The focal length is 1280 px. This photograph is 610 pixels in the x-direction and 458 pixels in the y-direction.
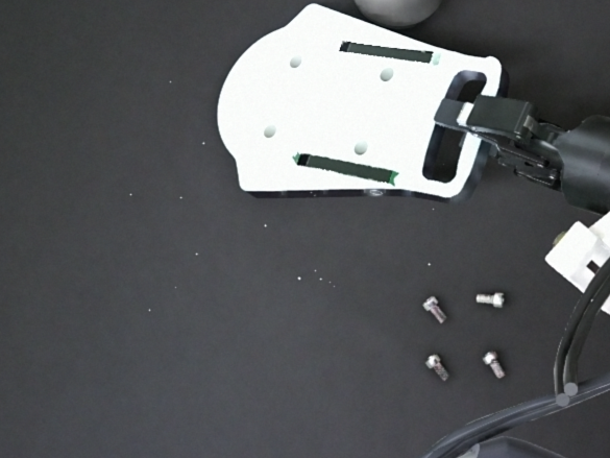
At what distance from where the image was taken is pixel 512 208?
1177mm

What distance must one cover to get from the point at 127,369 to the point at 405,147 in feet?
1.102

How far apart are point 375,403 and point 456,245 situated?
161 mm

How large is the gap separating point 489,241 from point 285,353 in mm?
214

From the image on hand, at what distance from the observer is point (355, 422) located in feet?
3.801

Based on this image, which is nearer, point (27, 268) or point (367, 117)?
point (367, 117)

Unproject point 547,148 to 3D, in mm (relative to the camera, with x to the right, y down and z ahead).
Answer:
(186, -61, 971)

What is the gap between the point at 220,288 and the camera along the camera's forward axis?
119.5cm

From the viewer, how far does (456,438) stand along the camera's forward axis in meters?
0.539

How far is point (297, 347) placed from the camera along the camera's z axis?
117.7 centimetres

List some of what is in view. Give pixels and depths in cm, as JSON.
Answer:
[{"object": "metal mounting plate", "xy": [338, 68], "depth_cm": 114.9}]

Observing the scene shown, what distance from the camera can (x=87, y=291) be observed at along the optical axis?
120.9 centimetres

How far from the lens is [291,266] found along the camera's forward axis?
1191 millimetres

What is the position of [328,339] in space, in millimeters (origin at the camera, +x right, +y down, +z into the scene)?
(22, 101, 1175)

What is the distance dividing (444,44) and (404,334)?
27.9cm

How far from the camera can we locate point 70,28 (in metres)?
1.260

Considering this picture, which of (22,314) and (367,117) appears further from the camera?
(22,314)

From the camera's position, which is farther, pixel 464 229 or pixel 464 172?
pixel 464 229
